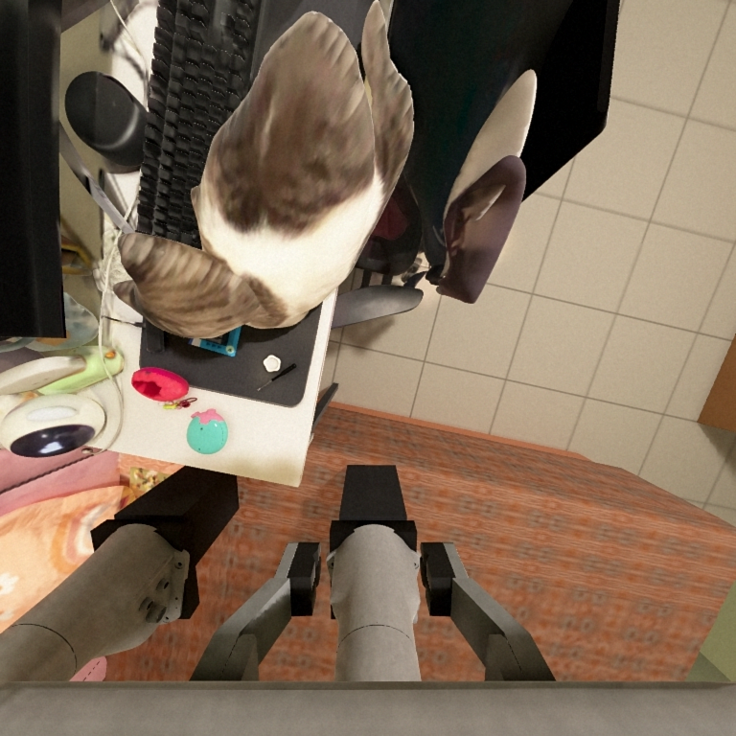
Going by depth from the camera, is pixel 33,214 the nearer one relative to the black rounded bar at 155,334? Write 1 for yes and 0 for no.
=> 1
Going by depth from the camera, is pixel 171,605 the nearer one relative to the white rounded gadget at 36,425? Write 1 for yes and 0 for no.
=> 0
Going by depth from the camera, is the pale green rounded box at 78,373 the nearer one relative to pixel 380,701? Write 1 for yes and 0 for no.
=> 0
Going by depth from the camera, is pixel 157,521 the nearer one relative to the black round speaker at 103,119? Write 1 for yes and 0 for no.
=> 0
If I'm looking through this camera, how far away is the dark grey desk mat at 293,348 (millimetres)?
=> 395
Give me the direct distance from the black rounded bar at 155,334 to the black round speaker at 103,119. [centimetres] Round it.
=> 31
